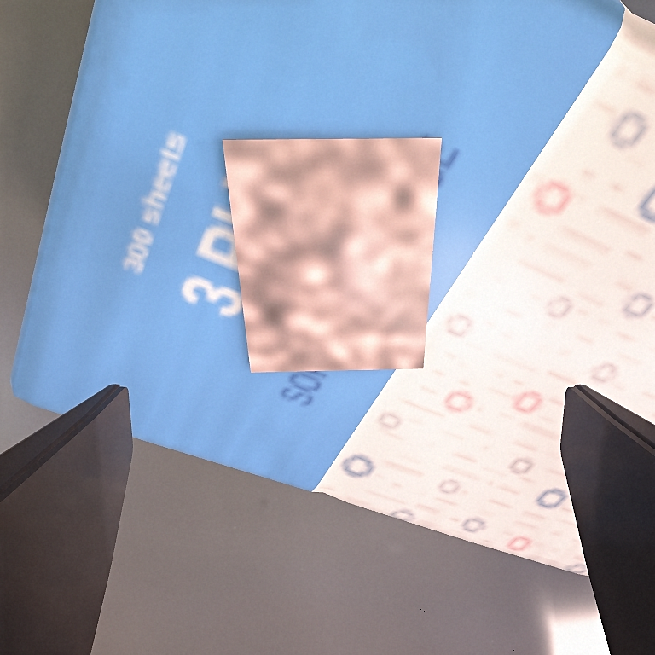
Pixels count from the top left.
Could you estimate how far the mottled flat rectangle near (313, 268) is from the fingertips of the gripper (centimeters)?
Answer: 5.1
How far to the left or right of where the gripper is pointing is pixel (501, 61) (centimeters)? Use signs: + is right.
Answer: 3.1
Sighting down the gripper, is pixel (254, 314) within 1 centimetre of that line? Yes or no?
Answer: no
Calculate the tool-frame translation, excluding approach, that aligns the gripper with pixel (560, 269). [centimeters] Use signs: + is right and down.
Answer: [5.3, -1.6]
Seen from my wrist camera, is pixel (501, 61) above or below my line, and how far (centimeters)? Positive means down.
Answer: -6.0
